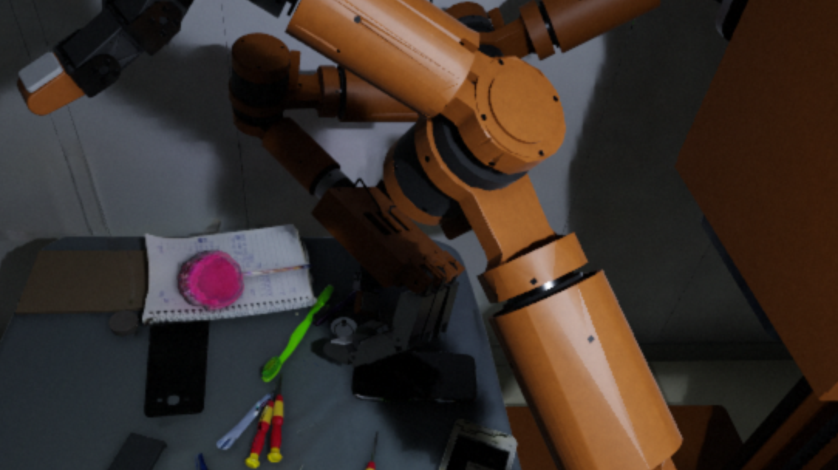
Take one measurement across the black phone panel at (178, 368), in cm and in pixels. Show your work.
Physical size ≈ 7.4 cm
Opposite edges: (147, 366), (206, 370)
Apparent size = √((206 − 147)² + (370 − 366)²) = 59 px
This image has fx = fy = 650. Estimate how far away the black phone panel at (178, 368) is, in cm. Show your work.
Depth = focal length × physical size / apparent size = 650 × 7.4 / 59 = 81.5 cm
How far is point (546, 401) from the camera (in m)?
0.362
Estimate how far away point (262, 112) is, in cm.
76.3
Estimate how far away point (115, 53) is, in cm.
38.5
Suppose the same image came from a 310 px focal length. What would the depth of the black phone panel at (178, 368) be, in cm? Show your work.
Depth = focal length × physical size / apparent size = 310 × 7.4 / 59 = 38.9 cm
